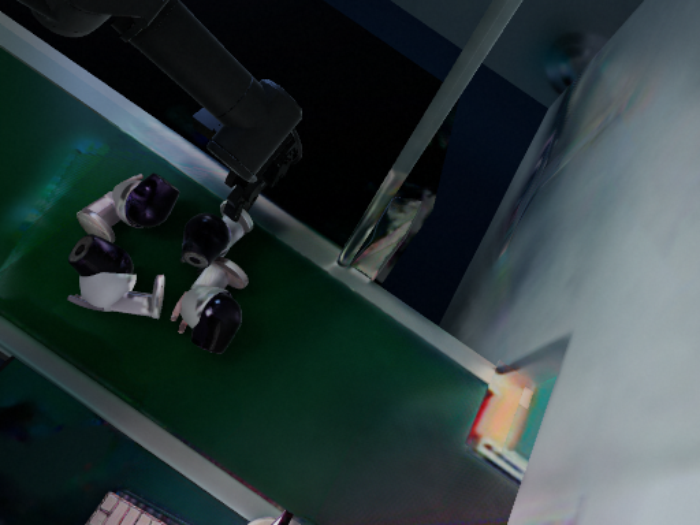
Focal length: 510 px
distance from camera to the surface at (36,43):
112.2 centimeters
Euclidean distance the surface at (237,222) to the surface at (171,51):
45.9 centimeters
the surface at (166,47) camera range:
59.1 centimeters
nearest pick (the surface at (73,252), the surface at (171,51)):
The surface at (171,51)
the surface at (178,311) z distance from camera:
89.2 centimeters
